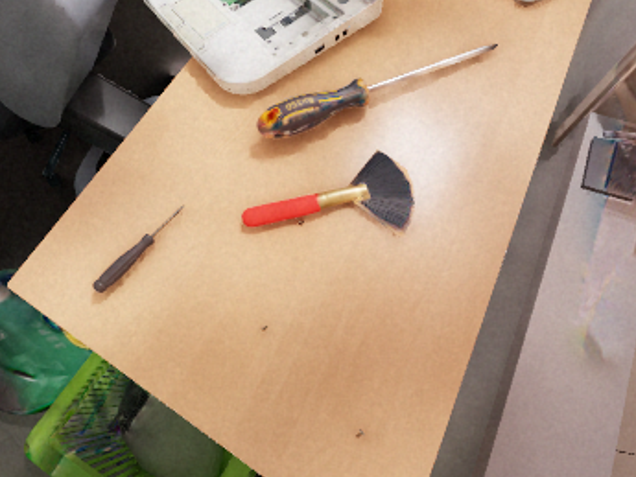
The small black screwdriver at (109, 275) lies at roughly 289 mm from the camera.
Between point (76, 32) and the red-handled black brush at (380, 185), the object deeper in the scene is point (76, 32).
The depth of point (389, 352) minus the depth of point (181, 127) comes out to -79 mm.
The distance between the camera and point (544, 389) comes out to 380 mm.
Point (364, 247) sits 314 mm from the camera.
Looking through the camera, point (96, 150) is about 965 mm away.
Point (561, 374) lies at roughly 385 mm from the camera.
